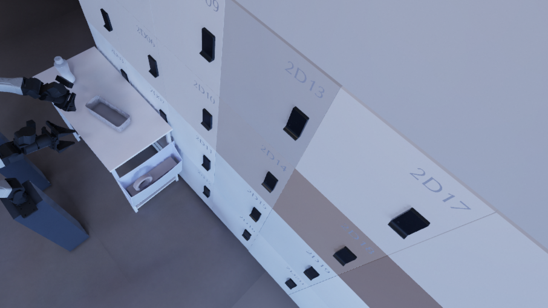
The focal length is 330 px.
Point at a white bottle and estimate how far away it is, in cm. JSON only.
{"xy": [65, 67], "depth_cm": 184.1}
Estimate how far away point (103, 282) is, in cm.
211.9
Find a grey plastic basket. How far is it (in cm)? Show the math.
Position in the image: (112, 120)
Endpoints: (89, 101), (127, 125)
Span in the image = √((127 − 89)² + (125 − 101)²) = 45 px
Real span ≈ 25.3 cm
Depth = focal length × real span ÷ span in the image = 330 × 25.3 ÷ 45 = 185.5 cm
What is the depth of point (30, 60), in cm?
291.9
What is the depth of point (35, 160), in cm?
247.1
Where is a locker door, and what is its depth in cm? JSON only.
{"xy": [90, 6], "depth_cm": 173.7}
